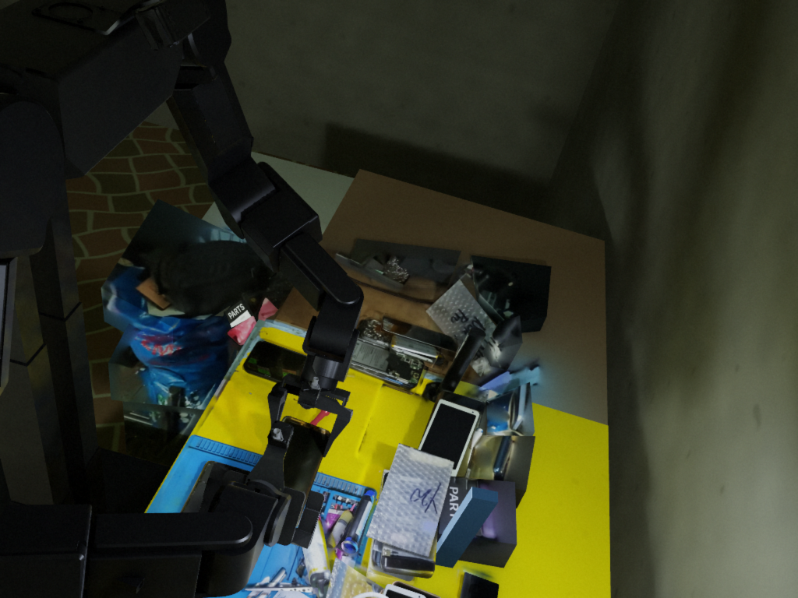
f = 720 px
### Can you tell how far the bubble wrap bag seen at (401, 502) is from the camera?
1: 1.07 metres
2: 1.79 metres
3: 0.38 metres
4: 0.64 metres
1

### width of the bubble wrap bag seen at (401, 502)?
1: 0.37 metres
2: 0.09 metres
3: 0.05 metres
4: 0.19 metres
2

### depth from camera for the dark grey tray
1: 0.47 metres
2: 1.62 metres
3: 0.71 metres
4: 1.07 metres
2

